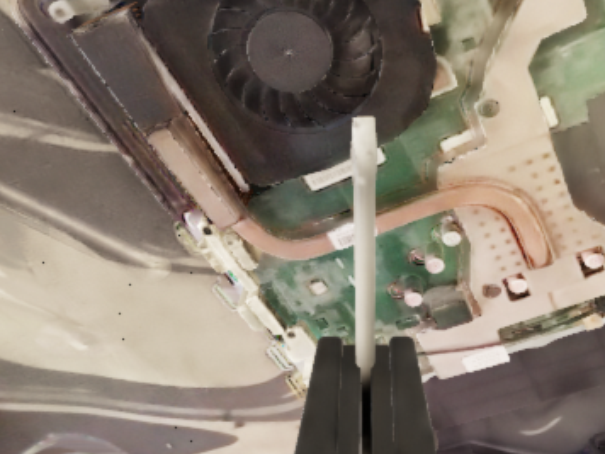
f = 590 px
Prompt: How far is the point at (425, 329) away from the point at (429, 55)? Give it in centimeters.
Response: approximately 10.1 centimeters

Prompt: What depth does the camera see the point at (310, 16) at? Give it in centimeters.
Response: approximately 15.1 centimeters

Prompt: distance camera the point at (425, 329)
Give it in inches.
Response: approximately 8.2 inches

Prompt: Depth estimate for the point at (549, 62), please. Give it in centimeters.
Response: approximately 15.4 centimeters

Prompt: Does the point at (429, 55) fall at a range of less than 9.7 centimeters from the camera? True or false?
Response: false

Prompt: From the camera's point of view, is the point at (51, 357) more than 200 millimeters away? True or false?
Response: true

